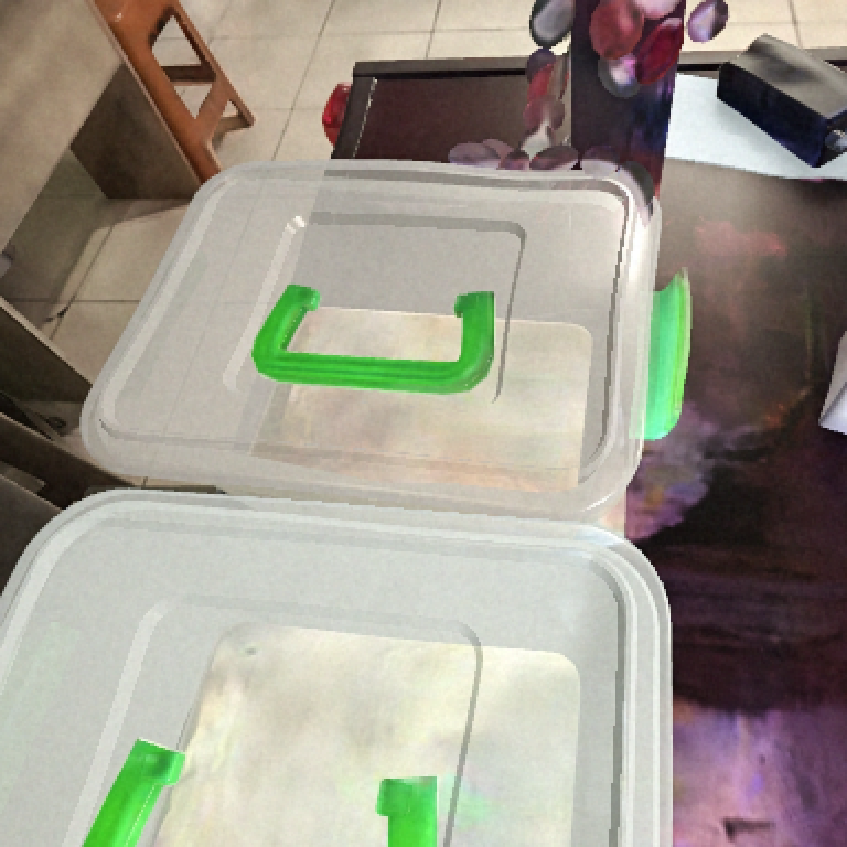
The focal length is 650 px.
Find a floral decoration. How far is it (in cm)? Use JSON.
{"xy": [616, 76], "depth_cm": 31.7}
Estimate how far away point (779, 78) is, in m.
0.505
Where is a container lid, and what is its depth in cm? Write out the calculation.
Location: (389, 345)
Endpoints: (135, 310), (648, 351)
Size in the image = √((648 - 135)² + (351 - 310)²) = 515 px
Physical size ≈ 23.6 cm
Depth = focal length × physical size / size in the image = 650 × 23.6 / 515 = 29.8 cm
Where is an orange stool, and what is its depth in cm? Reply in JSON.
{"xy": [144, 25], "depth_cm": 159.7}
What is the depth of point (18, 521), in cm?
54.3
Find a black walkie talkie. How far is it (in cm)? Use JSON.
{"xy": [799, 122], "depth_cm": 49.1}
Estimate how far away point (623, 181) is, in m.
0.318
